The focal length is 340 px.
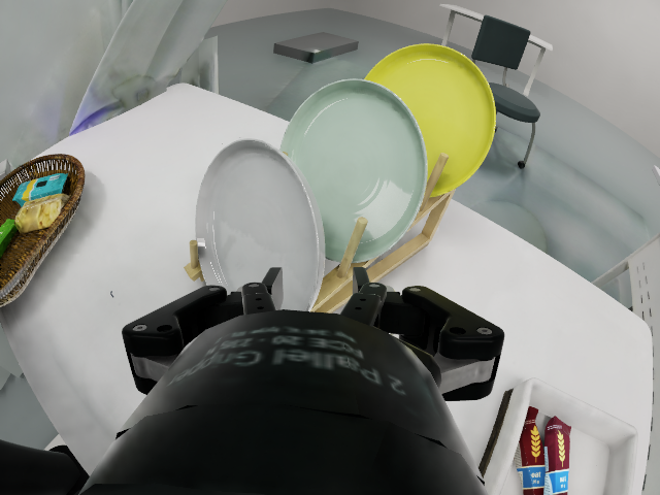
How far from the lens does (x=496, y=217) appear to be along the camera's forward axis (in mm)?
1695

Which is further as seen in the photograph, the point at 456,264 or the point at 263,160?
the point at 456,264

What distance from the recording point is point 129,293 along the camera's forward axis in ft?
1.16

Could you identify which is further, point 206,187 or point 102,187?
point 102,187

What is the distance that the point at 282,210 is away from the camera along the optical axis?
276 mm

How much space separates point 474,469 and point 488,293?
424 mm

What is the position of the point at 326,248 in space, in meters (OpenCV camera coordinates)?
(-0.004, 0.001, 0.357)

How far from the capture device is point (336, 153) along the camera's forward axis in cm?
33.9

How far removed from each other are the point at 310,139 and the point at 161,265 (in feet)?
0.79

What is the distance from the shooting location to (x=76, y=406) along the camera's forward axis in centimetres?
25.5

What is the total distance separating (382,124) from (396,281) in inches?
7.87

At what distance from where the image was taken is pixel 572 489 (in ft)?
0.78

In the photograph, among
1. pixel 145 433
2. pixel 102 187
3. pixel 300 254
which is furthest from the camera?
pixel 102 187

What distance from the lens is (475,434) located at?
0.29 meters

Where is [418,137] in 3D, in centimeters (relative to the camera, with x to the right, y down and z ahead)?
(7.6, -9.5, 27.5)

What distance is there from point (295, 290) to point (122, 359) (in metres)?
0.21

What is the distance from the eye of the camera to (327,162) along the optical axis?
349mm
